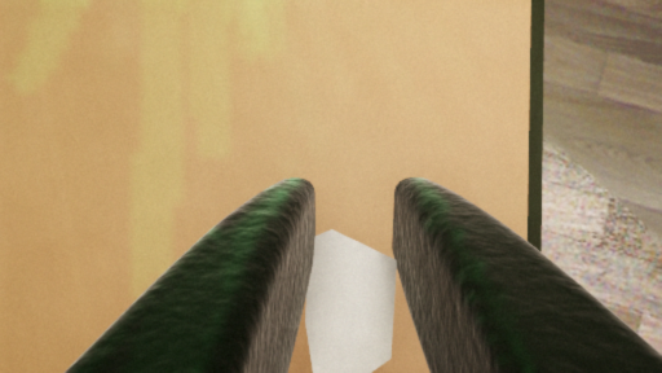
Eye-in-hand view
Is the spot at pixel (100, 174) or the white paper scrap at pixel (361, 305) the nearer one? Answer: The white paper scrap at pixel (361, 305).
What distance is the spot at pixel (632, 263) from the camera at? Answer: Approx. 92.6 cm.
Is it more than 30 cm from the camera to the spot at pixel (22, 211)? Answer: No.
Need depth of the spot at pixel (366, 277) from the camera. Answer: Approx. 9.9 cm.
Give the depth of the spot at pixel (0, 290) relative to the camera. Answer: Approx. 16.6 cm.
